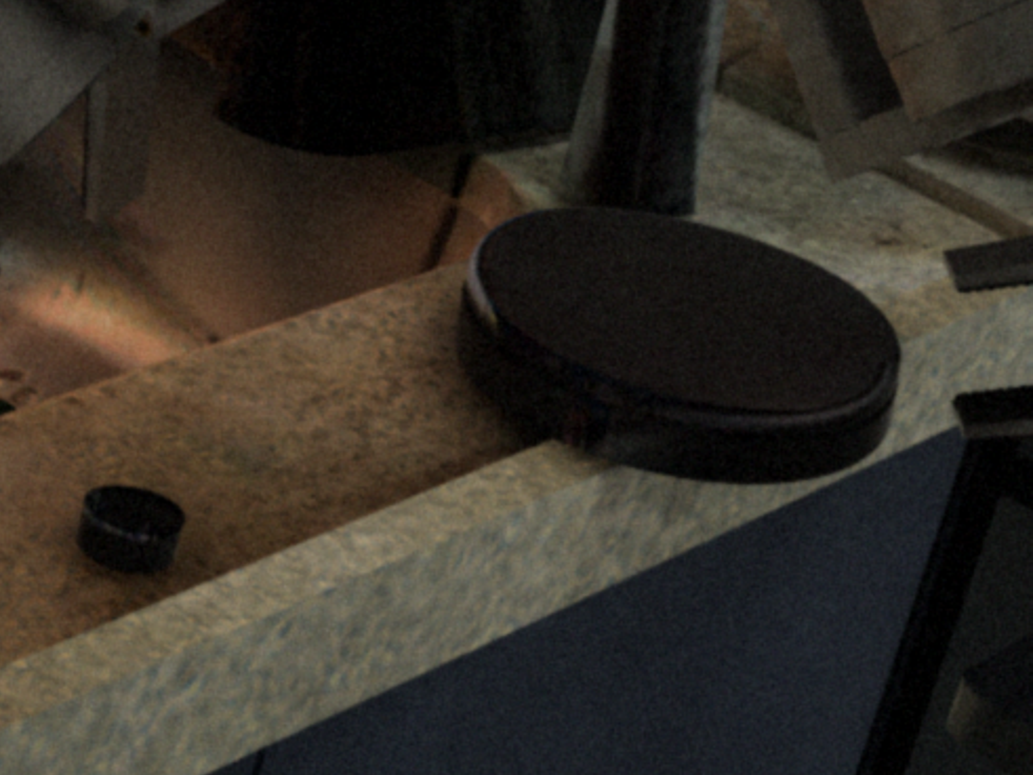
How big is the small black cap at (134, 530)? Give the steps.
True size ~ 2.9 cm
Endpoints: (80, 517), (178, 542)
Apparent size = sqrt((178 - 80)**2 + (542 - 517)**2) = 101 px
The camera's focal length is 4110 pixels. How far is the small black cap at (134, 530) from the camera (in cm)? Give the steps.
Distance from the camera = focal length * true size / apparent size = 4110 * 2.9 / 101 = 118.0 cm
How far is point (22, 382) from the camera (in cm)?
160.7
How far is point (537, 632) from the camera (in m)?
1.371
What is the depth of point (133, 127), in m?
1.235
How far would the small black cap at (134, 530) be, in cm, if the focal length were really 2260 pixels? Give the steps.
Distance from the camera = focal length * true size / apparent size = 2260 * 2.9 / 101 = 64.9 cm
